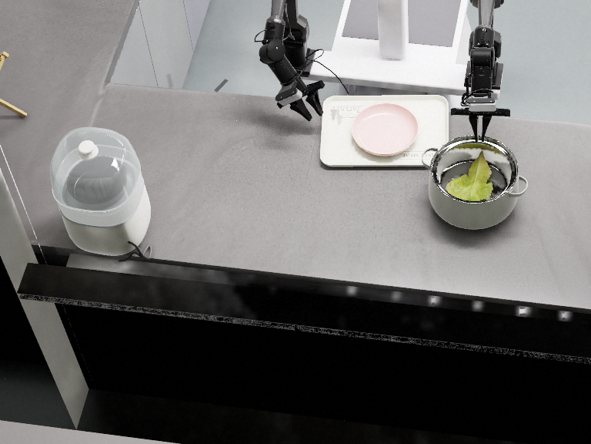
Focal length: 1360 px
Depth reading at the pink plate at [368, 126]? Answer in a sentence.
The camera depth at the pink plate at [368, 126] is 4.07 m.
Not the pixel distance, the real one: how far is the appliance lid at [110, 166] from the electric pot at [506, 193]? Answer in a sentence.
The vector from the appliance lid at [110, 166] to the electric pot at [506, 193] has a length of 1.08 m.
Between the spot at [21, 418] and the electric pot at [506, 193], which is further from where the shot was taken? Answer in a sentence.
In terms of distance to the camera, between the electric pot at [506, 193] and the spot at [21, 418] the larger belongs to the spot at [21, 418].
What's the distance to the spot at [118, 334] from the camera position? Answer in a sentence.
The estimated depth of the spot at [118, 334] from the camera is 4.25 m.
